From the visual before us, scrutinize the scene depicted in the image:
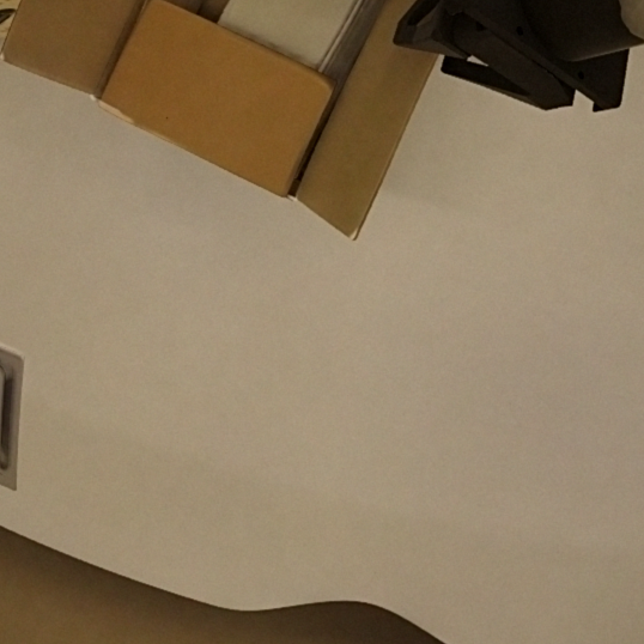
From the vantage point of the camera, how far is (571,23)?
9.19 inches

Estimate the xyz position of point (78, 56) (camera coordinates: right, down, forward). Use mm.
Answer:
(-160, -155, 396)

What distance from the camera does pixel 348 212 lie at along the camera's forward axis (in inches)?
14.40

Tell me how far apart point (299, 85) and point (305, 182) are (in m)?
0.058

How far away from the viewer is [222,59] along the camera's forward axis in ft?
1.314

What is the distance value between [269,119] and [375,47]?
7.7 centimetres

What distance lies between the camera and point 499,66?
27.4cm

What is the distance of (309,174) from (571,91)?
172 millimetres

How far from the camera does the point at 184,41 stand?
1.317 feet

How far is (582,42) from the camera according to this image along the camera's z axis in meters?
0.240

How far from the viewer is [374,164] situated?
356 mm

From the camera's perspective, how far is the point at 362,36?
464 mm

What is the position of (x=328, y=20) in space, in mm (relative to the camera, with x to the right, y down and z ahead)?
(-1, -195, 424)

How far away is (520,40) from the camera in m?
0.248

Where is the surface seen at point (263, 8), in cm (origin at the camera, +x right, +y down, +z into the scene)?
(-4.6, -20.4, 42.9)
